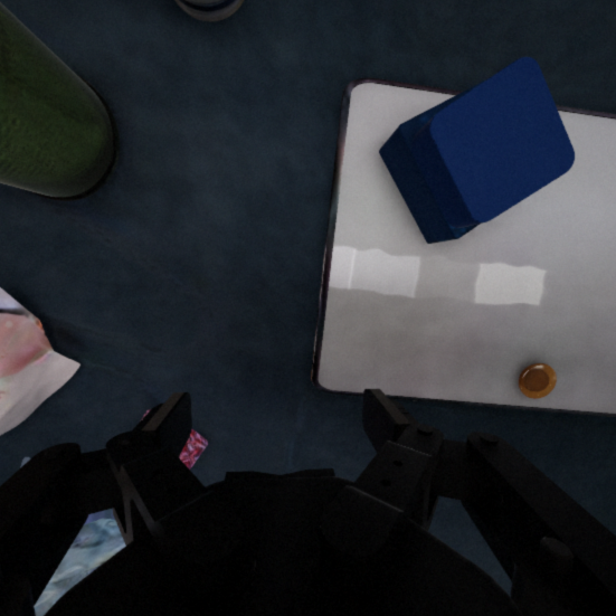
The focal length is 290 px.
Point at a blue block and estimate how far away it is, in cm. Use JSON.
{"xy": [438, 176], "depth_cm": 16.2}
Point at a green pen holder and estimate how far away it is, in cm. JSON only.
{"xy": [45, 140], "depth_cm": 15.2}
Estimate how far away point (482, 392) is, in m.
0.239
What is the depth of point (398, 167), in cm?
19.2
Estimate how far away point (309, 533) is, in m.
0.062
